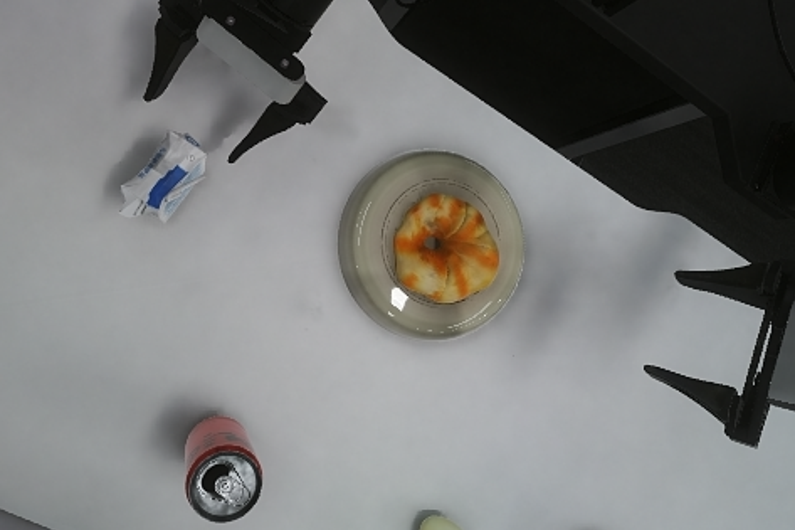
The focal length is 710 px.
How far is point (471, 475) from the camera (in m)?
0.771
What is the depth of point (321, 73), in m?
0.737
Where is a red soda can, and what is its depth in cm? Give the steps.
Pixel: (214, 445)
Edges: (184, 469), (261, 469)
Size in pixels = 261 - 184 = 77 px
True size: about 5.8 cm
Distance from the camera = focal length * true size / size in pixels = 710 * 5.8 / 77 = 53.5 cm
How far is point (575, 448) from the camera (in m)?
0.817
